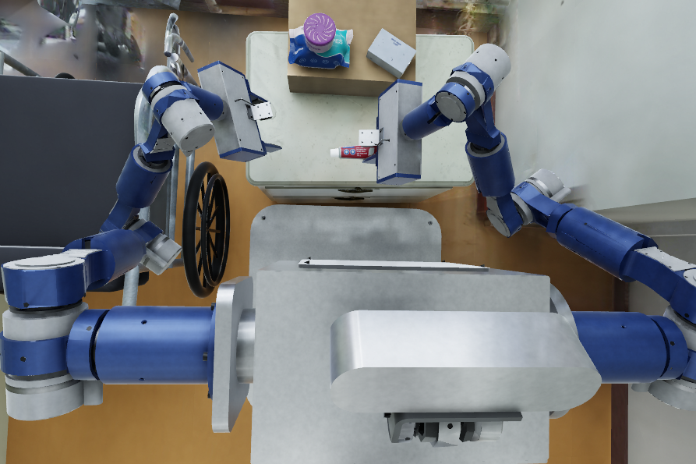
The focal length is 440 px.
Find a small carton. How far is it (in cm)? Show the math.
Location: (389, 58)
Edge pixels: (373, 42), (408, 65)
Apparent span = sqrt((408 - 373)**2 + (65 - 42)**2) = 42 px
Real span ~ 8.7 cm
Distance from the camera = focal length * real span / apparent span = 440 * 8.7 / 42 = 91.1 cm
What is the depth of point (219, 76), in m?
0.72
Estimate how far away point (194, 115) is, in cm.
56.8
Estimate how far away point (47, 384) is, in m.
0.44
